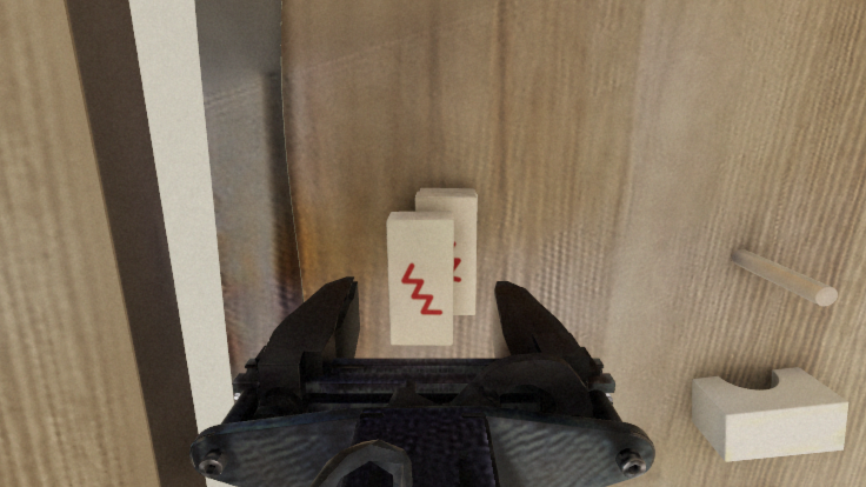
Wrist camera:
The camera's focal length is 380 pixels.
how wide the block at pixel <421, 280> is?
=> ~1 inch
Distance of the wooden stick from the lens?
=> ~7 inches
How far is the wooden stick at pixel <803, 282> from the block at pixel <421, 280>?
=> ~7 inches
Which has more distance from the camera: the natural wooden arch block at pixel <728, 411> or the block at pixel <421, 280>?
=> the natural wooden arch block
